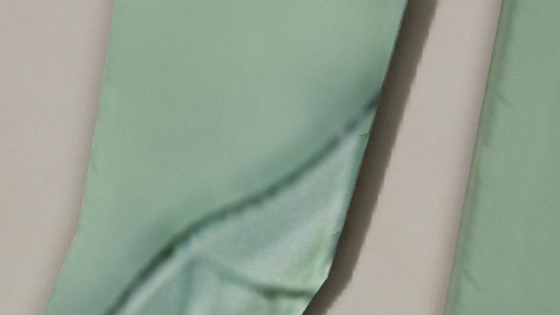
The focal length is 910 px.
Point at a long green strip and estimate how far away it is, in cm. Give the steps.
Pixel: (236, 188)
Edge pixels: (86, 178), (336, 248)
Span in the image = √((336 - 86)² + (248 - 178)²) = 260 px
Real span ≈ 4.6 cm
Distance = focal length · real span / span in the image = 910 · 4.6 / 260 = 16.1 cm
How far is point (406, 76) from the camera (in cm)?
17.0
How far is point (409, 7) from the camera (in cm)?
16.9
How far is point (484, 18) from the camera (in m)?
0.169
